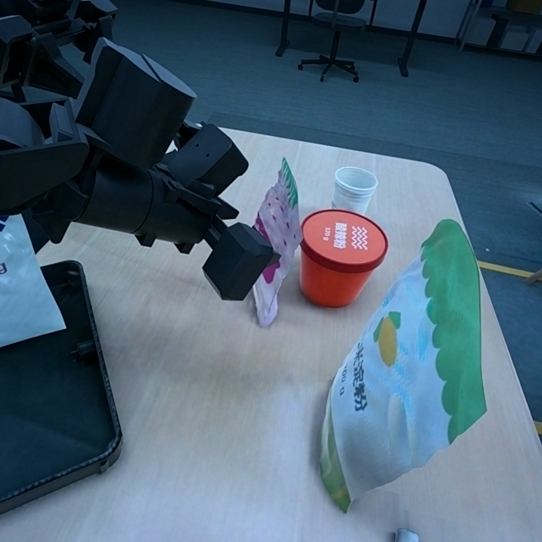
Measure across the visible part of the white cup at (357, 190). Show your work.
Physical span ≈ 6.4 cm
Edges: (334, 186), (372, 194)
Apparent span = sqrt((372 - 334)^2 + (194 - 186)^2) = 39 px
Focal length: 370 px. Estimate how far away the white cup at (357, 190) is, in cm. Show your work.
Distance from the camera = focal length * physical span / apparent span = 370 * 6.4 / 39 = 60.7 cm
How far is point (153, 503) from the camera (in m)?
0.34
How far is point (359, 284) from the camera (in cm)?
50.0
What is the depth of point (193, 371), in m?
0.44
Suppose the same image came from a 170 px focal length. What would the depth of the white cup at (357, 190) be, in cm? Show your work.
Distance from the camera = focal length * physical span / apparent span = 170 * 6.4 / 39 = 27.9 cm
